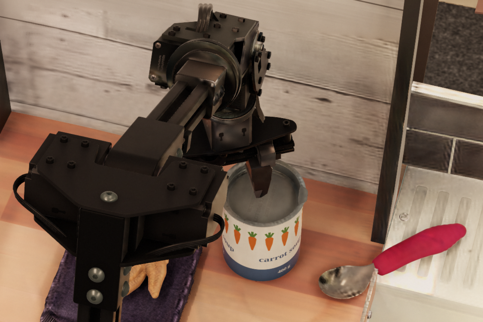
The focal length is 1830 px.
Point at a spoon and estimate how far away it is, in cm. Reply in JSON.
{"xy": [347, 286], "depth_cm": 142.6}
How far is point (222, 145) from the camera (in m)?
1.30
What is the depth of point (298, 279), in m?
1.43
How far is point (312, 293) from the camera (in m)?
1.42
